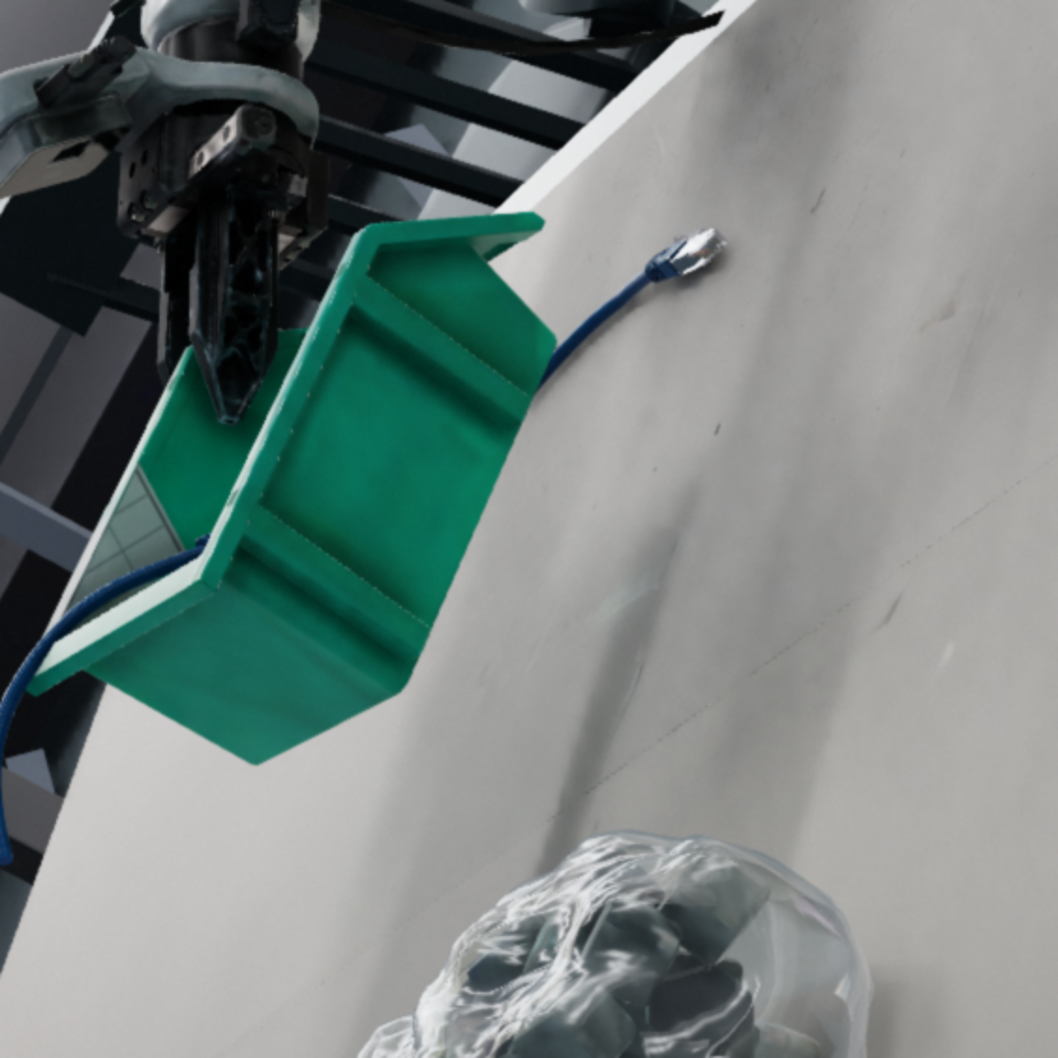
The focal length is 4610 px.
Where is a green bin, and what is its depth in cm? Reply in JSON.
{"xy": [417, 468], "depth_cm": 140.3}
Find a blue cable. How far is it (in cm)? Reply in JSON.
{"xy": [90, 604], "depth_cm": 143.8}
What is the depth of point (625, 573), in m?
1.488
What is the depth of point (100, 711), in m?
2.009
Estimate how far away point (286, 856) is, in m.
1.661
